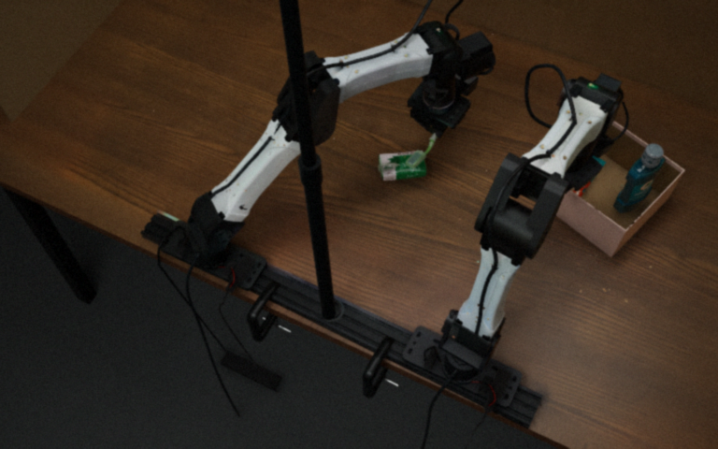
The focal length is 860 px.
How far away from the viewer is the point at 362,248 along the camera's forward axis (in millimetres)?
1634

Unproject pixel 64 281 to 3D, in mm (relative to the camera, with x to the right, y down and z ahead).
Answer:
(-836, 160, 2440)

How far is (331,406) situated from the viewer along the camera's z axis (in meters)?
2.24

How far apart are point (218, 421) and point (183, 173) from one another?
78.9 cm

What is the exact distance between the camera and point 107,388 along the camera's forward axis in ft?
7.46

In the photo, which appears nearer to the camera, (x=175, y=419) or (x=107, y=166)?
(x=107, y=166)

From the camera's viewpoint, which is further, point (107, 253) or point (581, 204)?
point (107, 253)

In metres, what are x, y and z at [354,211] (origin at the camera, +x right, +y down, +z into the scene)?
(-0.008, -0.025, 1.676)

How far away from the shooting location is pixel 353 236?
164.8 centimetres

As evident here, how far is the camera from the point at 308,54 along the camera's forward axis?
1.35 meters

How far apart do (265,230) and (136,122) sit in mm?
388

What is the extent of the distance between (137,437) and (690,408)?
4.504ft

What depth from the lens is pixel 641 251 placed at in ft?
5.32

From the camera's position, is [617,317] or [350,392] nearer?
[617,317]

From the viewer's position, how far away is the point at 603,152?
4.825ft

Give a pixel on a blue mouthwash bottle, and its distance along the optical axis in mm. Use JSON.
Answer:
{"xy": [639, 186], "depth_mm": 1586}

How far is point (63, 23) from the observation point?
1827 mm

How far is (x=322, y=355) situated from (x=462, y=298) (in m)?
0.82
